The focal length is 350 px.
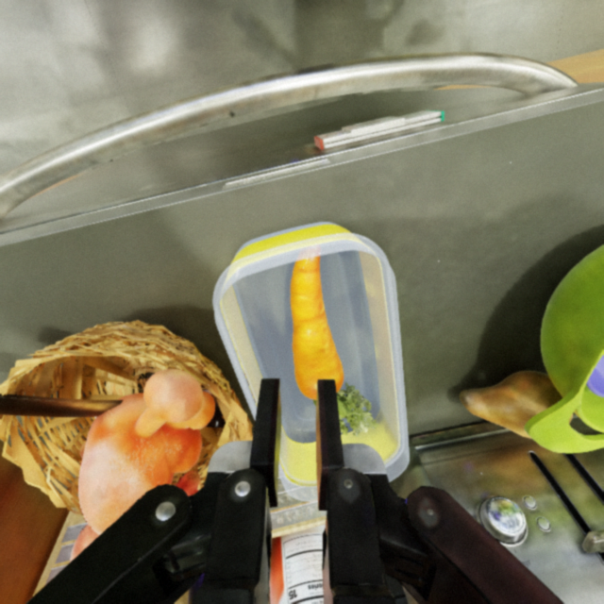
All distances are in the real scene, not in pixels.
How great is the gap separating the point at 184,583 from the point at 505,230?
305 millimetres

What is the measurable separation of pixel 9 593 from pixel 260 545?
1.235ft

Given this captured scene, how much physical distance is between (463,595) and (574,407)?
0.844ft

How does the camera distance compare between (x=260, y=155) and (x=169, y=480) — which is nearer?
(x=169, y=480)

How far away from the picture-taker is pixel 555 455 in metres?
0.356

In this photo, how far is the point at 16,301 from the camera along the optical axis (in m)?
0.257

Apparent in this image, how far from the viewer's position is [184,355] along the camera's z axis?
0.234 metres

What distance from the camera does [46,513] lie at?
347 mm

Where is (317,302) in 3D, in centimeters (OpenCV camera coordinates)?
(1.2, 0.0, 25.7)

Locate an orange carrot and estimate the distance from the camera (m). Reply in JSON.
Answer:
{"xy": [315, 346], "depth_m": 0.265}

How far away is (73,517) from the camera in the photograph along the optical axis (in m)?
0.363

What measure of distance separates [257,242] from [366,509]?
0.188m

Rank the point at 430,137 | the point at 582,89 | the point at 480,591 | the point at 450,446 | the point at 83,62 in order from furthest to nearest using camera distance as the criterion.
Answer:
the point at 83,62, the point at 450,446, the point at 582,89, the point at 430,137, the point at 480,591

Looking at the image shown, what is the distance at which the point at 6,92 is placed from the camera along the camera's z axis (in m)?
0.867

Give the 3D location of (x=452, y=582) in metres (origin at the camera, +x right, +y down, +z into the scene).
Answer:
(0.032, 0.060, 0.074)

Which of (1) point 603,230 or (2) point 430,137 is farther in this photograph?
(1) point 603,230

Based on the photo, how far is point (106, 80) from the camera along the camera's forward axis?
88.3cm

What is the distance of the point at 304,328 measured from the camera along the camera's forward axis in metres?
0.262
